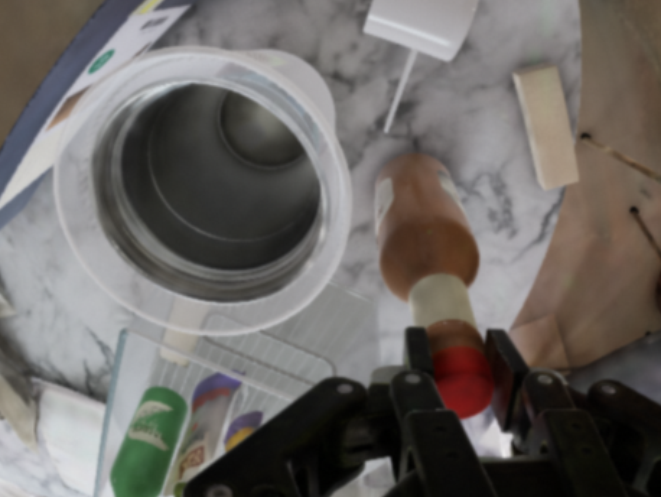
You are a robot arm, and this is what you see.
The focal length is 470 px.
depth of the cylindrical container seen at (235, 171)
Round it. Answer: 0.28 m
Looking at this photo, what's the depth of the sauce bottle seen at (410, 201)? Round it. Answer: 0.23 m
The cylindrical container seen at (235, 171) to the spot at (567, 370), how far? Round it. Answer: 1.39 m
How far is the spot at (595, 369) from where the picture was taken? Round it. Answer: 0.76 m
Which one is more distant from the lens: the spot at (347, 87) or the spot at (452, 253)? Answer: The spot at (347, 87)
